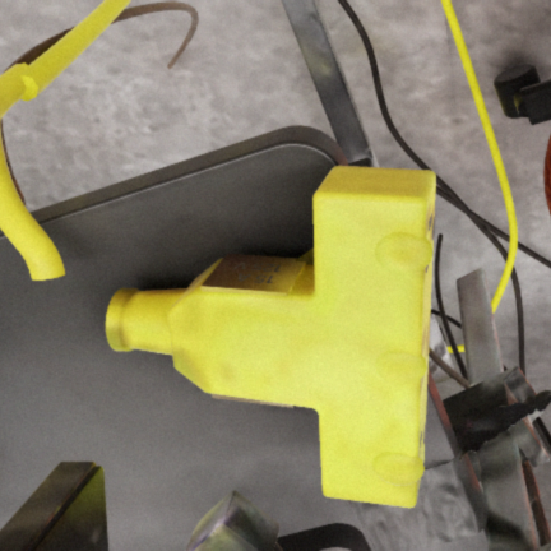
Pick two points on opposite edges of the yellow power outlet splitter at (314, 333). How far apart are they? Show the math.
True span ≈ 10.2 cm
Edge pixels: (106, 324), (429, 338)
Span in pixels = √((429 - 106)² + (338 - 324)²) = 323 px
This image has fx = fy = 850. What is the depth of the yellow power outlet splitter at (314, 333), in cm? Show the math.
Depth = focal length · true span / span in pixels = 850 · 10.2 / 323 = 26.8 cm
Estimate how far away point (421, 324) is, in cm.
24.6
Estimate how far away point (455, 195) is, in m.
1.09
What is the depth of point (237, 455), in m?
0.32
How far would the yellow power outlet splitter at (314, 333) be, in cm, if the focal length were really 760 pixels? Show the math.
Depth = focal length · true span / span in pixels = 760 · 10.2 / 323 = 24.0 cm
